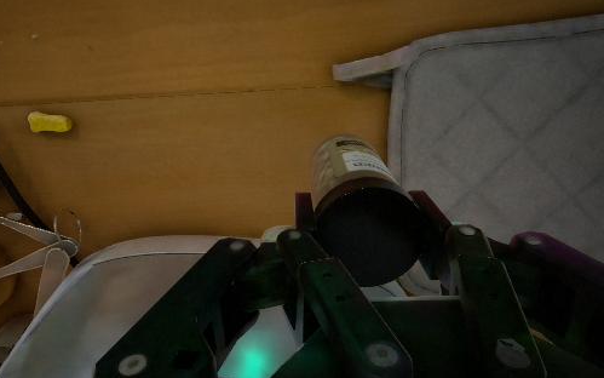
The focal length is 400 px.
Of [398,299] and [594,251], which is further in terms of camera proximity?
[594,251]

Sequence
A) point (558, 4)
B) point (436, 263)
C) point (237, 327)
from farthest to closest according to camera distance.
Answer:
1. point (558, 4)
2. point (436, 263)
3. point (237, 327)

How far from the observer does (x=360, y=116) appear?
28.3cm

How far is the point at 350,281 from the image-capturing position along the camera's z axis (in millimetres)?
96

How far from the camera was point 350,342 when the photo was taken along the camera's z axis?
78 mm

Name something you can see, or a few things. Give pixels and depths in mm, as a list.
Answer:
- black power cord (1,173): 281 mm

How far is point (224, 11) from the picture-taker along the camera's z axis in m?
0.26

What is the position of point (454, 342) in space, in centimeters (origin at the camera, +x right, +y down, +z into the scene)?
(3.3, 3.3, 8.7)

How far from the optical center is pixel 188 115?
0.929ft

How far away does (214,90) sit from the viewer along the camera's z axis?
0.907 feet

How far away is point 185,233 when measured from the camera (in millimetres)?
318

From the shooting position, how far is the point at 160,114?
0.928 feet

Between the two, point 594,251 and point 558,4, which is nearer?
point 558,4

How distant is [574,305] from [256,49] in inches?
8.96

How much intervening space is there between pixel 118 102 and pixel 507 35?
0.27m

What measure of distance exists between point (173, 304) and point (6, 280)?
0.31m

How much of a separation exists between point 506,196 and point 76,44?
0.32 metres

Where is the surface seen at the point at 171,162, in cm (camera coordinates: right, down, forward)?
(-9.7, -1.9, 29.6)
